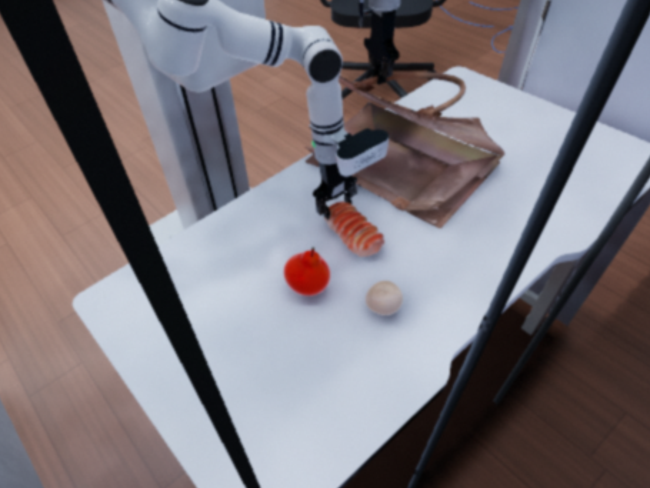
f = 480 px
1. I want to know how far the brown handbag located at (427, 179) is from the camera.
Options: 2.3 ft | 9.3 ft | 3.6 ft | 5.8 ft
3.6 ft
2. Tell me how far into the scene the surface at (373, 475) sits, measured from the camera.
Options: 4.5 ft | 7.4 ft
4.5 ft
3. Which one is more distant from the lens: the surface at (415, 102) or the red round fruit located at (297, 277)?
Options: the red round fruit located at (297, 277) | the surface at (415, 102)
the surface at (415, 102)
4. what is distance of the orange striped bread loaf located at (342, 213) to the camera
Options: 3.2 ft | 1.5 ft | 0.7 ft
3.2 ft
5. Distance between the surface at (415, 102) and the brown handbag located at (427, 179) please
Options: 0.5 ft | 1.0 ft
1.0 ft
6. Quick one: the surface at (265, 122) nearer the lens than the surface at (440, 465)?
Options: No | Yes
No
